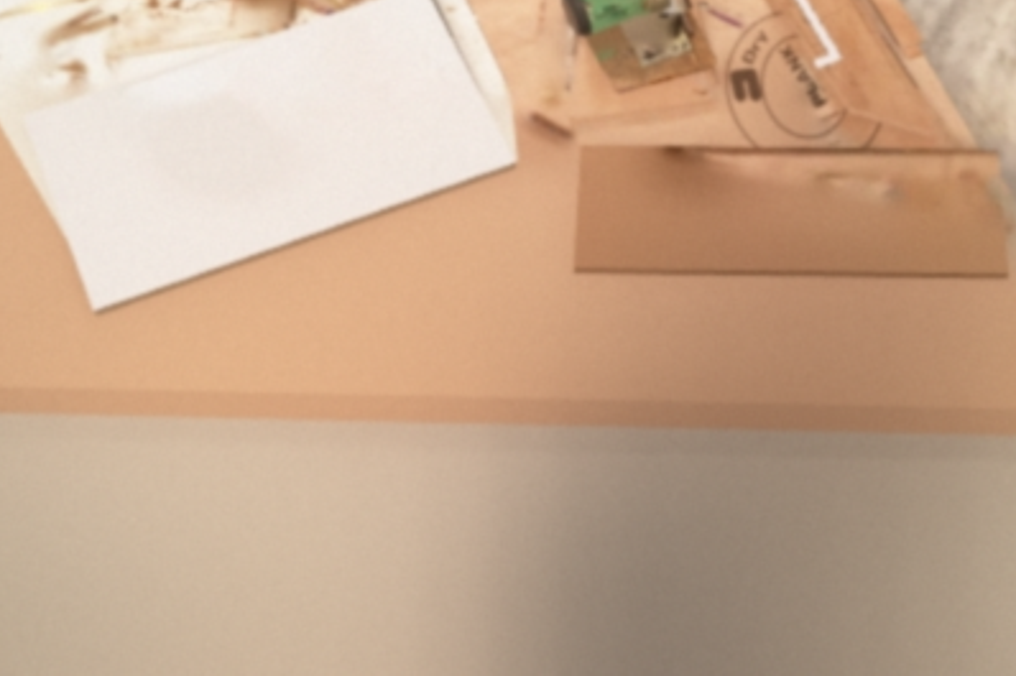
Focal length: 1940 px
[request] Estimate how far from the lens the white panel at (284,118) is.
[reply] about 3.37 metres
[request] Give me a length estimate for the white panel at (284,118).
[reply] about 0.73 metres
[request] Estimate the true distance between the wooden plank at (892,103) and the white panel at (284,118).
[reply] about 1.06 metres
